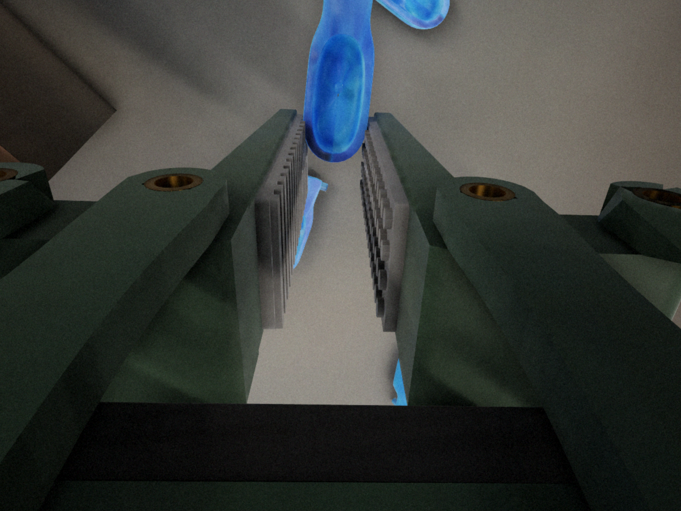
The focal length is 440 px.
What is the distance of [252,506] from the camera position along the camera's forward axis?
0.81 inches

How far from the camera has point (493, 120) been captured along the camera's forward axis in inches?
6.90

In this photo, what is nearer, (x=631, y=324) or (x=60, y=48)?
(x=631, y=324)

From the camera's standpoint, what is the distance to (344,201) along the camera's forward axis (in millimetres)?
179

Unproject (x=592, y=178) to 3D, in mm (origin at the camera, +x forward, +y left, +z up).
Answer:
(198, -115, 35)

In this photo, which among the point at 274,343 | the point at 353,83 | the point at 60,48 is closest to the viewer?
the point at 353,83

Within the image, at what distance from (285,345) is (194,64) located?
0.411 feet

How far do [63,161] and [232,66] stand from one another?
0.245 ft

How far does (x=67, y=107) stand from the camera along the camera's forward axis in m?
0.11

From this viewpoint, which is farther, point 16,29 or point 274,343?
point 274,343

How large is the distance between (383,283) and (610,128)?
175 millimetres

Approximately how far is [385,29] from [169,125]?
0.08 metres

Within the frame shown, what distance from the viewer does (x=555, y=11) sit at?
0.16 meters

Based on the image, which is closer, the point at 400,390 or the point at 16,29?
the point at 16,29

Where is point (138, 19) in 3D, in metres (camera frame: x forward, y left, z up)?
(0.137, 0.063, 0.073)

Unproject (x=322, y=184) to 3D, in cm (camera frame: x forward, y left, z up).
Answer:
(16.6, 0.7, 2.7)

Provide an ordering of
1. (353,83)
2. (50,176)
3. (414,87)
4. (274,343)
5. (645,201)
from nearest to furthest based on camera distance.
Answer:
(645,201) → (50,176) → (353,83) → (414,87) → (274,343)

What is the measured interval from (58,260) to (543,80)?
0.19 meters

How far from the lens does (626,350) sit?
0.080ft

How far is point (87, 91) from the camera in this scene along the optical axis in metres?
0.14

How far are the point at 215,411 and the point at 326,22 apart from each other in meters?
0.10

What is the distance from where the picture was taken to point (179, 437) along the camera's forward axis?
0.03m

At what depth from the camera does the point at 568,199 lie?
0.659 ft
